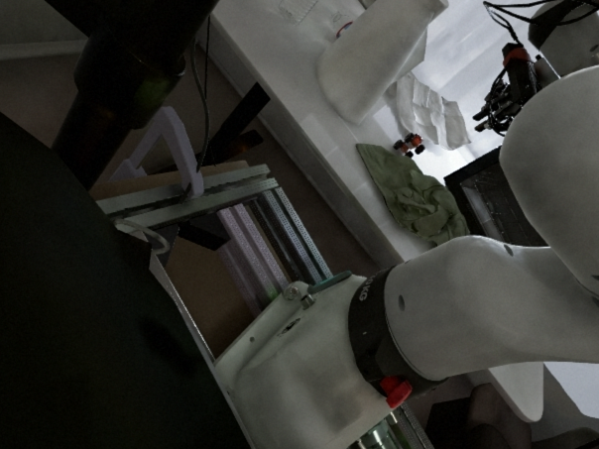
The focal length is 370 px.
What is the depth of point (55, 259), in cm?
19.2
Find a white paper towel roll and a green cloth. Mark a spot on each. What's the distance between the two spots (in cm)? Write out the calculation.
White paper towel roll: at (387, 31), depth ~ 79.5 cm
Green cloth: at (412, 193), depth ~ 83.8 cm
Gap across the image ~ 34.9 cm
Depth gap = 83.8 - 79.5 = 4.3 cm
Straight-line distance = sqrt(gap across the image**2 + depth gap**2) = sqrt(34.9**2 + 4.3**2) = 35.2 cm
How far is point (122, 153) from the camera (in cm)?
126.7
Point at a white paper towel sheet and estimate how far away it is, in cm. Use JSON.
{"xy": [446, 132], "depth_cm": 119.1}
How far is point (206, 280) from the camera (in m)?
0.433
